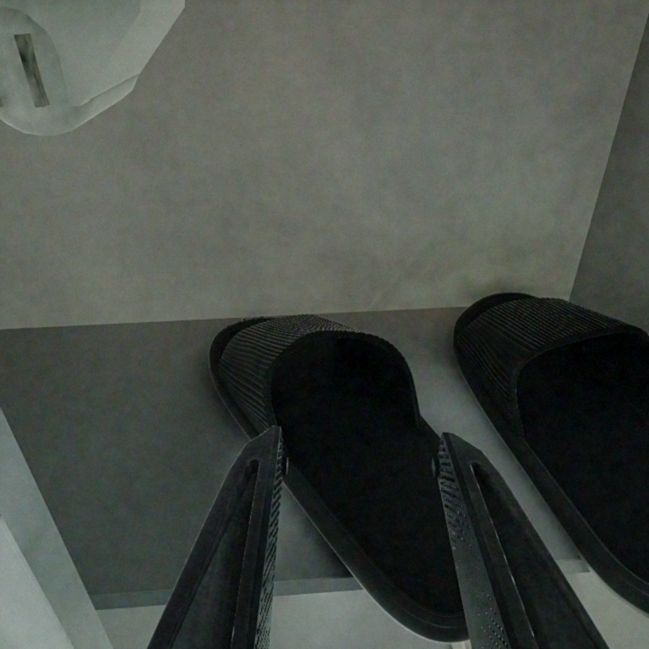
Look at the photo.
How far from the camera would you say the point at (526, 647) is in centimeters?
approximately 6.1 centimetres
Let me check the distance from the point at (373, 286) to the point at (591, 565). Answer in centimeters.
approximately 25.2 centimetres
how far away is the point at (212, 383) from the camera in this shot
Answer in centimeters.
approximately 35.9 centimetres
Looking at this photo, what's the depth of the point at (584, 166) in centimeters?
approximately 38.3 centimetres
